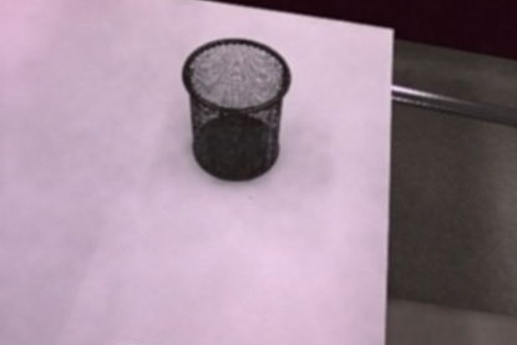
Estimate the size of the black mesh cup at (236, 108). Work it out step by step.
True span: about 13.0 cm
Opposite edges: (236, 38), (236, 181)
Apparent span = 181 - 38 = 143 px
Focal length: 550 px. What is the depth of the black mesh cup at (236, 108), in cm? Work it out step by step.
Distance = focal length * true span / apparent span = 550 * 13.0 / 143 = 50.0 cm
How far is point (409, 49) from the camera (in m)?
1.68
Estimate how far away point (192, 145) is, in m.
0.53
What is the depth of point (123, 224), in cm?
47.3
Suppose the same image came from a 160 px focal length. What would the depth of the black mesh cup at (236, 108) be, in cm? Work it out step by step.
Distance = focal length * true span / apparent span = 160 * 13.0 / 143 = 14.5 cm
